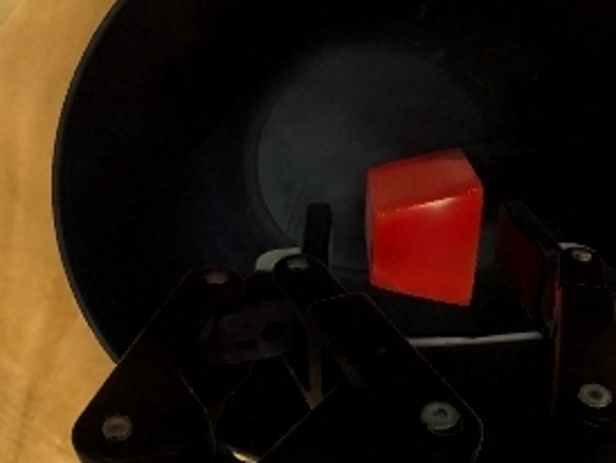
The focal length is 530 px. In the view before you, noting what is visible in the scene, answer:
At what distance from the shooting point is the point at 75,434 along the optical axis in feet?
0.239

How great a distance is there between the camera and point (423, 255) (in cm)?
14.8

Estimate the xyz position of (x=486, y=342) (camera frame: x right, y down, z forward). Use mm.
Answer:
(34, 22, 96)

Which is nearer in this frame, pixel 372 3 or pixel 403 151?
pixel 372 3

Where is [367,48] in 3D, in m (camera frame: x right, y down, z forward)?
(0.019, -0.059, 0.161)

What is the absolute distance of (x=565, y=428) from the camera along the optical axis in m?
0.070

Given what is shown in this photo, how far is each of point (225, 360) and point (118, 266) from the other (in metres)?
0.051

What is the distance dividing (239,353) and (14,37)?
144 mm

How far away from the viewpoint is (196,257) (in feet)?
0.592

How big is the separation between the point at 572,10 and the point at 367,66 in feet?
0.222

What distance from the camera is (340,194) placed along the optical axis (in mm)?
183

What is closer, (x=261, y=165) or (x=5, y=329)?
(x=261, y=165)

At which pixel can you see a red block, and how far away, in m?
(432,261), 0.149 m

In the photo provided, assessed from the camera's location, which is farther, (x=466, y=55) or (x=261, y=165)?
(x=261, y=165)

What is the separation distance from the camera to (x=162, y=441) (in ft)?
0.238

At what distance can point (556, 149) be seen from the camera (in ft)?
0.538

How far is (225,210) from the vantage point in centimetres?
18.6
